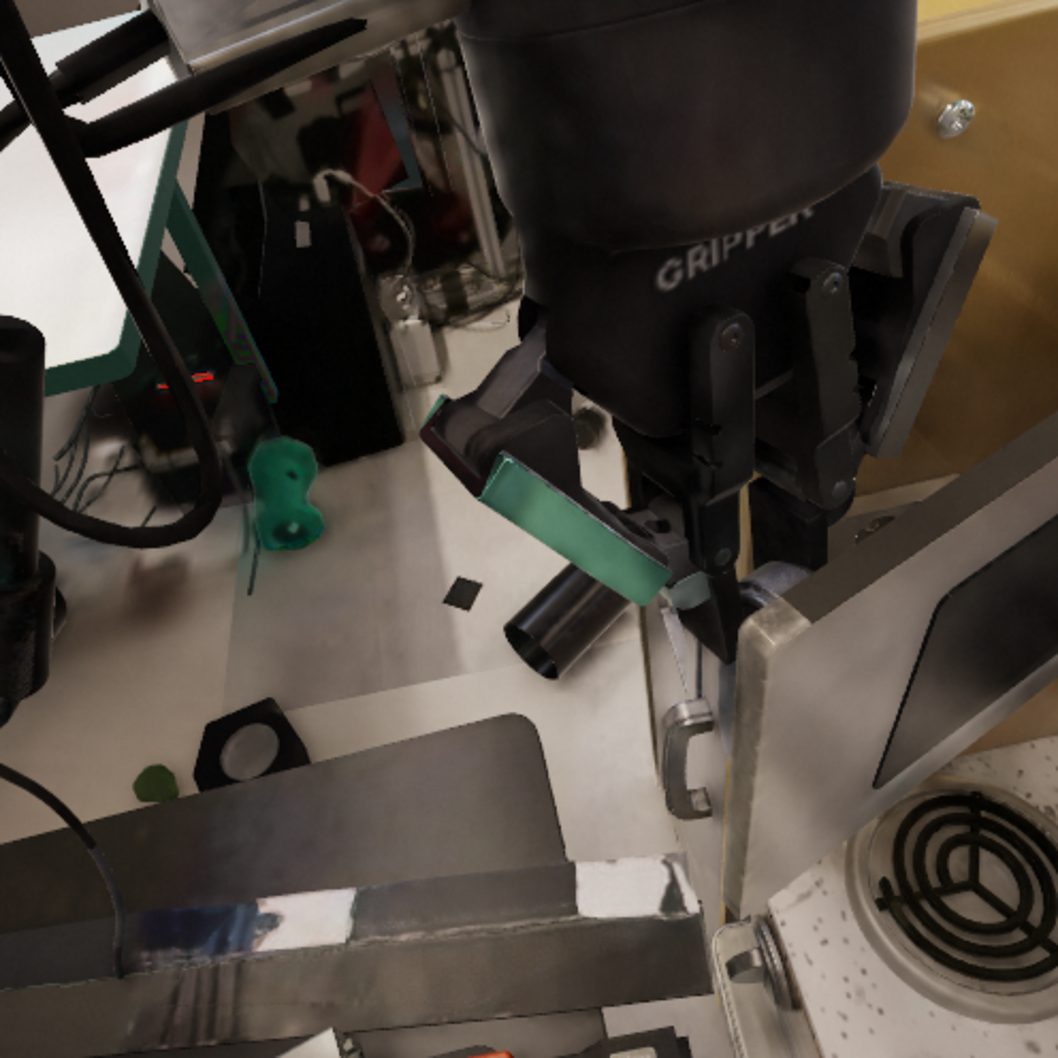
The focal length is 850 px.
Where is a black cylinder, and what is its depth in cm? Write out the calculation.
Pixel: (564, 600)
Edges: (538, 593), (590, 645)
Span in the image = √((590 - 538)² + (645 - 593)²) = 74 px
Real span ≈ 10.7 cm
Distance = focal length · real span / span in the image = 850 · 10.7 / 74 = 122.9 cm
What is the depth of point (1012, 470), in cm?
18.3
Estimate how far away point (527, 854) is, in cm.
41.5
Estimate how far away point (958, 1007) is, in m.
0.452
